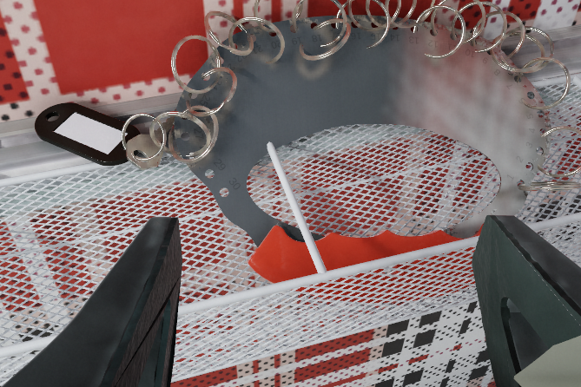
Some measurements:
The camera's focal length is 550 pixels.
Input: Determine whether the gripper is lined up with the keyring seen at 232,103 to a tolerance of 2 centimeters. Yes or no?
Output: no
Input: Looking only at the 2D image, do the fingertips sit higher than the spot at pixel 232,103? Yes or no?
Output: no
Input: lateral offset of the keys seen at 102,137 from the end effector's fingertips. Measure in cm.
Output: 8.0 left
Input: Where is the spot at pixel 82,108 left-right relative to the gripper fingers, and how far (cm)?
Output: 9.2 left
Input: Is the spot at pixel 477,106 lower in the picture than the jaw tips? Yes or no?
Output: no
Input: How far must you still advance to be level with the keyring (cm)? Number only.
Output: 11.7
